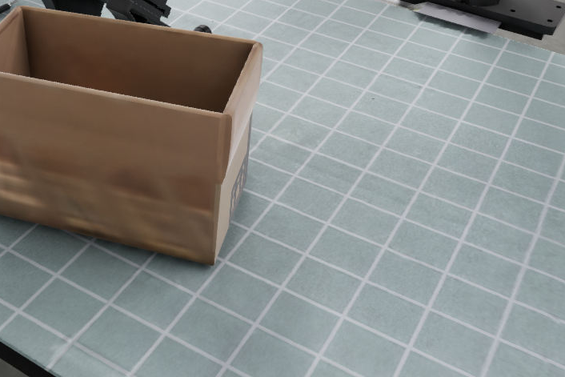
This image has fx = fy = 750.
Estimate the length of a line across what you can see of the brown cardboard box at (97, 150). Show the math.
True size ≈ 16.3 cm
Opposite edges: (85, 235), (117, 19)
Size in pixels = √((117 - 85)² + (235 - 19)²) = 218 px
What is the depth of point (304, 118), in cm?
69.8
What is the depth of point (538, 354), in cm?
48.8
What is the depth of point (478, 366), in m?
0.480
